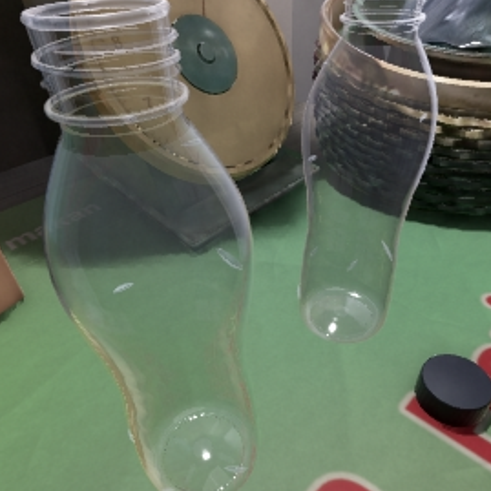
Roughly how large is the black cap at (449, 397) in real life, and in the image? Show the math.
True span: about 4.2 cm
Edges: (438, 421), (469, 359)
Span in the image = sqrt((469 - 438)^2 + (421 - 359)^2) = 69 px
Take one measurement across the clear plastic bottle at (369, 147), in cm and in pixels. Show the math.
True span: about 6.3 cm
Edges: (301, 139), (428, 155)
Span in the image = sqrt((428 - 301)^2 + (155 - 139)^2) = 128 px
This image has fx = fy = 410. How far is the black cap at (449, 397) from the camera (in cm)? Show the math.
Distance from the camera = focal length * true span / span in the image = 410 * 4.2 / 69 = 25.0 cm
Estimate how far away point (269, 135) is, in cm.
42.4
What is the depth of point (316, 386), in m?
0.260
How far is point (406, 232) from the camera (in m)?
0.384
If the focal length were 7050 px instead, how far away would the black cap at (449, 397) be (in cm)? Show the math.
Distance from the camera = focal length * true span / span in the image = 7050 * 4.2 / 69 = 429.1 cm
